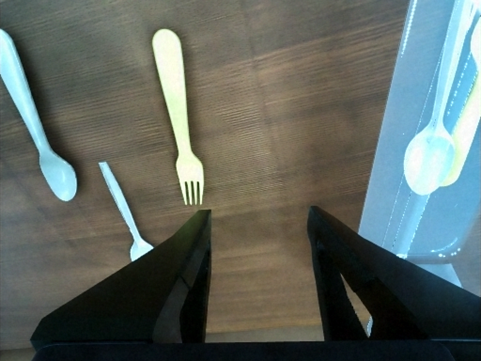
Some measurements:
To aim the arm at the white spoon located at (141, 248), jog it 127 mm to the left and 166 mm down.
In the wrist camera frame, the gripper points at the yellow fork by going up.
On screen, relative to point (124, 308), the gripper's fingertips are higher.
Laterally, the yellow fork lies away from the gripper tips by 59 mm to the left.
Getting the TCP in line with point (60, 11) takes 140 mm to the left and 82 mm up.
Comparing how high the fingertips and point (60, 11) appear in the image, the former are lower.
